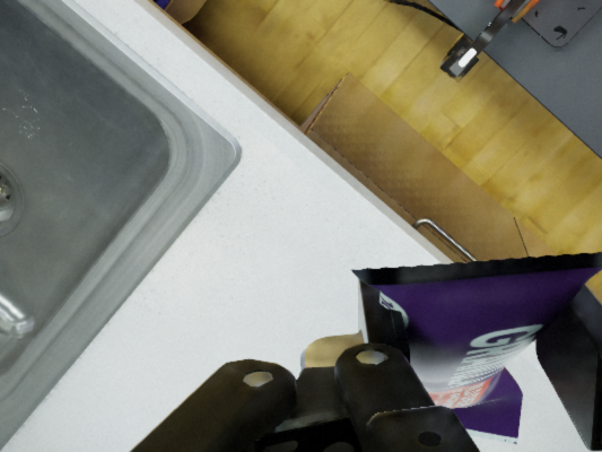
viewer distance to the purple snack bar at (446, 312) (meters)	0.143
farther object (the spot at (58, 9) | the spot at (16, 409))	spot at (16, 409)
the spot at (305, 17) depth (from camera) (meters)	1.566
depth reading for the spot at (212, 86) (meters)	0.766
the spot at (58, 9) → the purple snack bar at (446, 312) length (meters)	0.710
